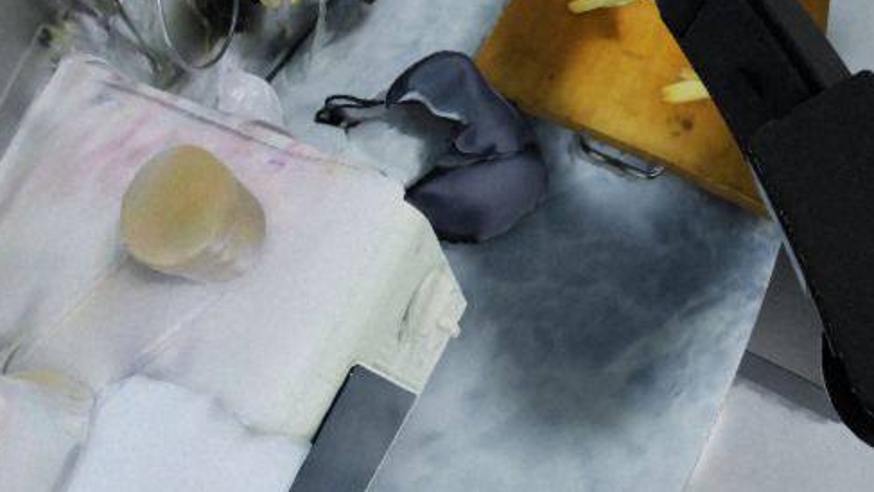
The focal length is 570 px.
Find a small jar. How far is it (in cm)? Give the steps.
Location: (176, 218)
Edge pixels: (167, 272), (222, 161)
Apparent size = √((222 − 167)² + (272 − 161)²) = 124 px
Actual size ≈ 5.7 cm
Depth = focal length × actual size / apparent size = 570 × 5.7 / 124 = 26.2 cm
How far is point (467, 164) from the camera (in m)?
0.512
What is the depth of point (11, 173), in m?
0.361
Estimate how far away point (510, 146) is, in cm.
49.3
